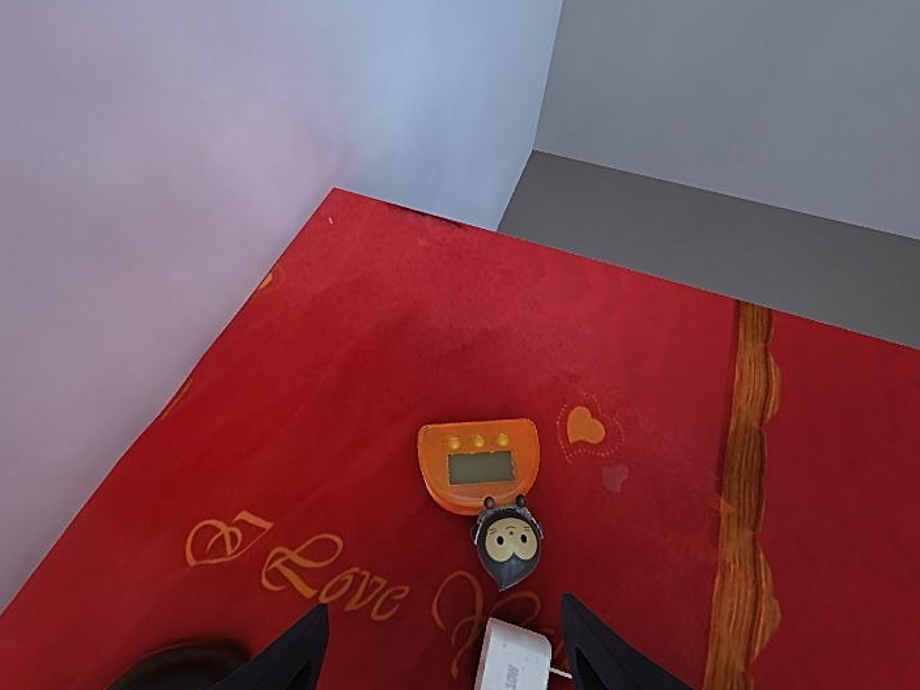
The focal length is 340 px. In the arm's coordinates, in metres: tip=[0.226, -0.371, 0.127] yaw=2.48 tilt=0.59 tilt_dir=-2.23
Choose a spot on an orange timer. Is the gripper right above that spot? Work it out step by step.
Orange timer: pixel (497, 476)
Spot straight below the gripper: (449, 577)
Gap right in the picture ≈ 0.026 m
Gap up in the picture ≈ 0.051 m
Picture right, in the arm's axes = (cos(yaw), sin(yaw)) = (cos(2.48), sin(2.48)) = (-0.789, 0.614)
Picture up, in the arm's axes = (-sin(yaw), cos(yaw)) = (-0.614, -0.789)
Move = gap right × picture right + gap up × picture up = 0.026 × (-0.789, 0.614) + 0.051 × (-0.614, -0.789) = (-0.052, -0.024) m
New position = tip + move = (0.226, -0.371) + (-0.052, -0.024) = (0.174, -0.395) m
Distance to move = √((-0.052)² + (-0.024)²) = 0.057 m
Lined up (within 0.02 m)? 0.057 ≥ 0.02, so no
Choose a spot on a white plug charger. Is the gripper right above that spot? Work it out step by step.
White plug charger: pixel (522, 660)
Spot straight below the gripper: (449, 577)
Gap right in the picture ≈ 0.035 m
Gap up in the picture ≈ -0.032 m
Picture right, in the arm's axes = (cos(yaw), sin(yaw)) = (cos(2.48), sin(2.48)) = (-0.789, 0.614)
Picture up, in the arm's axes = (-sin(yaw), cos(yaw)) = (-0.614, -0.789)
Move = gap right × picture right + gap up × picture up = 0.035 × (-0.789, 0.614) + (-0.032) × (-0.614, -0.789) = (-0.008, 0.047) m
New position = tip + move = (0.226, -0.371) + (-0.008, 0.047) = (0.218, -0.324) m
Distance to move = √((-0.008)² + 0.047²) = 0.048 m
Lined up (within 0.02 m)? 0.048 ≥ 0.02, so no
